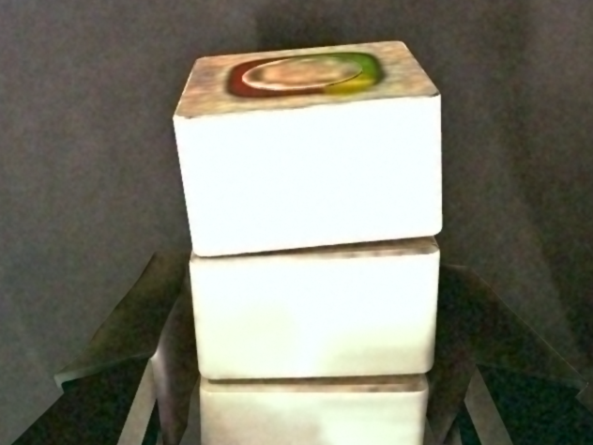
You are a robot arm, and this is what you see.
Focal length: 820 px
Camera-to-point [413, 116] range? Tell me briefly.
Looking through the camera, point [413, 116] is about 4.4 inches away.

Give the 3D distance separating the white block @ [327, 180] and point [413, 116]. Tell me briefly.
Measured point to point, the white block @ [327, 180] and point [413, 116] are 0.6 inches apart.

Distance to point [456, 59] exceeds distance to the white block @ [327, 180] by how much? Tell me briefly.
The depth gap between the white block @ [327, 180] and the farther point [456, 59] is 2.0 inches.

Point [398, 200] and point [476, 274]: which one is nearer to the camera? Tell me briefly.
For point [398, 200] versus point [476, 274], closer to the camera is point [398, 200].

Give me the range from the camera to point [371, 139]. Tell me briefly.
The camera sees point [371, 139] at a depth of 4.4 inches.

